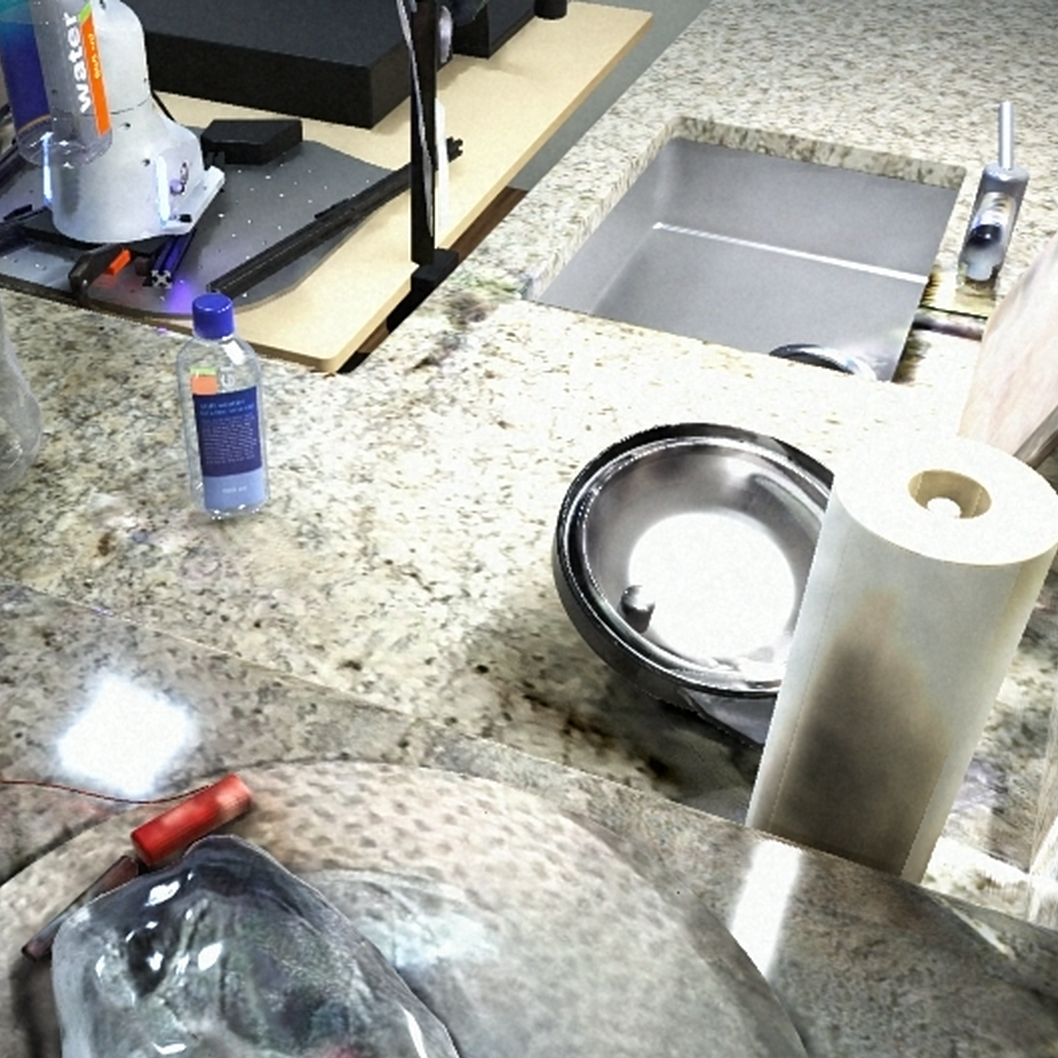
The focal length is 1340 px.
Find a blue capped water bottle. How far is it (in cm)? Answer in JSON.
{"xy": [211, 449], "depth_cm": 103.4}
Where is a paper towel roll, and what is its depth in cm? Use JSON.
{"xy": [874, 668], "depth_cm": 66.3}
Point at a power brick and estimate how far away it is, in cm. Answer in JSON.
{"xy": [263, 149], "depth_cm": 169.7}
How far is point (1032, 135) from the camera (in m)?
1.740
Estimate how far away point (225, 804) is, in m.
0.684
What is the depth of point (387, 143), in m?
1.794
